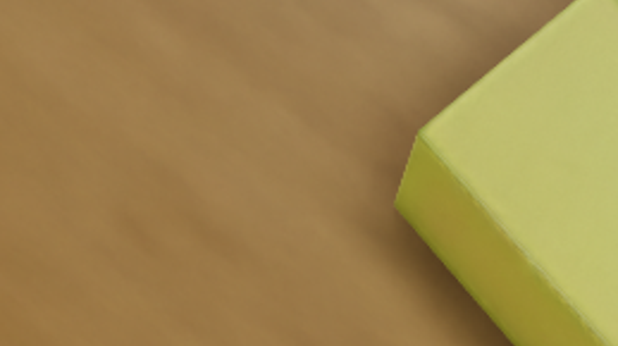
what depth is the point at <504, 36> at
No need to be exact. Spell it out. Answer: twenty-two centimetres
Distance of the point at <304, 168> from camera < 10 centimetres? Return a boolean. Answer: false
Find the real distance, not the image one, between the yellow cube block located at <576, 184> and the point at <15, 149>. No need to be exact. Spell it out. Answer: eight centimetres
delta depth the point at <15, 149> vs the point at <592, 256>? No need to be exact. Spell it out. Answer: four centimetres
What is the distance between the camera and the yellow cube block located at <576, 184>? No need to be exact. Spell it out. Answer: nineteen centimetres
